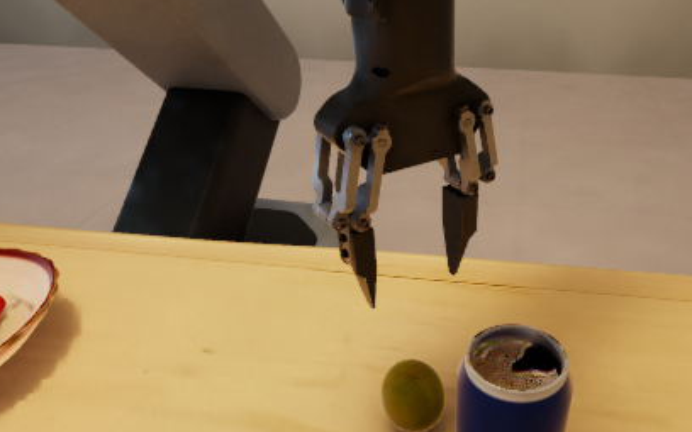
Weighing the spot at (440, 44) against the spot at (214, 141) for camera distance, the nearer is the spot at (440, 44).
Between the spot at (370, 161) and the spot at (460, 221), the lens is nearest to the spot at (370, 161).
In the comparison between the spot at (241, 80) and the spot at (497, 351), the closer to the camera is the spot at (497, 351).
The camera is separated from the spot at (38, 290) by 55 cm.
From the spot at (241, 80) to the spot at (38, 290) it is 42 cm.
